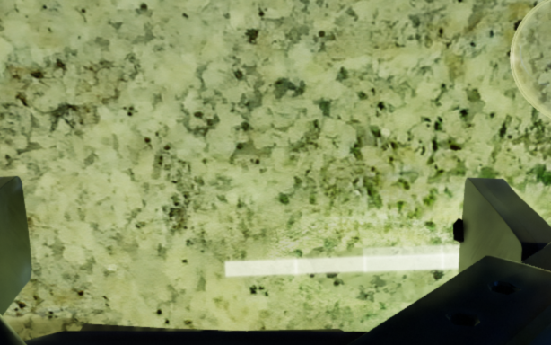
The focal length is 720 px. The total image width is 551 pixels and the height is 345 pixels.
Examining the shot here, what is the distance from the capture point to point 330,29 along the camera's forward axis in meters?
0.476

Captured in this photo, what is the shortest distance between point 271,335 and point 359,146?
1.437ft

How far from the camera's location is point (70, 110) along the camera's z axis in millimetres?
494

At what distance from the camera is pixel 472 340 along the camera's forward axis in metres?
0.062

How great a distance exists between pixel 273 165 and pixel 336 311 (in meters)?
0.134

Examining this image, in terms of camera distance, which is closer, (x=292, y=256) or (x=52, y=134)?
(x=52, y=134)

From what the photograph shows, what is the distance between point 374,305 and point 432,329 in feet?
1.677

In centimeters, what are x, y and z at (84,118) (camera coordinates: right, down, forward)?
(-13.1, -3.7, 49.6)

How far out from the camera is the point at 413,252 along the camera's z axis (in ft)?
1.789

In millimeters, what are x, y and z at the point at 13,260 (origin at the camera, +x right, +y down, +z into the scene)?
(-49, 17, 135)

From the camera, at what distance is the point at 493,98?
49.8cm

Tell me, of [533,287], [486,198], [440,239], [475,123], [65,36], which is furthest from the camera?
[440,239]

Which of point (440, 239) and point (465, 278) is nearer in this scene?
point (465, 278)

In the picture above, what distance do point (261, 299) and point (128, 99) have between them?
0.186m

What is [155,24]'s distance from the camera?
1.548 feet

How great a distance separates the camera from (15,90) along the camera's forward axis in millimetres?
487

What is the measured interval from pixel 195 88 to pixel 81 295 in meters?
0.188

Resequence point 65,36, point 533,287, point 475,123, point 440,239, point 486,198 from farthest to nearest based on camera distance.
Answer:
point 440,239, point 475,123, point 65,36, point 486,198, point 533,287

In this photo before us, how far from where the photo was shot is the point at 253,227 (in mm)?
533

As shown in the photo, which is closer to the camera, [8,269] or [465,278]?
[465,278]

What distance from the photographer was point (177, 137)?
503mm

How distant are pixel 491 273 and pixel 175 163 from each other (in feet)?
1.462

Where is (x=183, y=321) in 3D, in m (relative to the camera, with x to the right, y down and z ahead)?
(-0.072, 0.116, 0.565)
